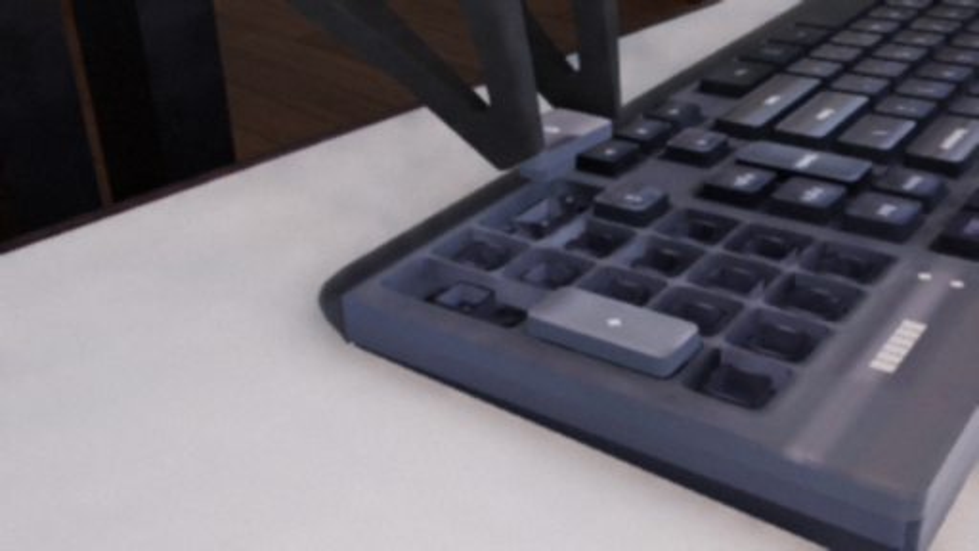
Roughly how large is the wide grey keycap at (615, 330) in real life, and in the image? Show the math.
Actual size ≈ 3.5 cm
Edges: (537, 304), (689, 355)
Apparent size = √((689 − 537)² + (355 − 304)²) = 160 px
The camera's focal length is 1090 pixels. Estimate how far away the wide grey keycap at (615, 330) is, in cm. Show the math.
Depth = focal length × actual size ÷ apparent size = 1090 × 3.5 ÷ 160 = 23.8 cm
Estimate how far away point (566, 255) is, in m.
0.266
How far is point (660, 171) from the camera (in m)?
0.308
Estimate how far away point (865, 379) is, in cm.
21.1
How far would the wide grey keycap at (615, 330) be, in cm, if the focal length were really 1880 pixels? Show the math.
Depth = focal length × actual size ÷ apparent size = 1880 × 3.5 ÷ 160 = 41.1 cm
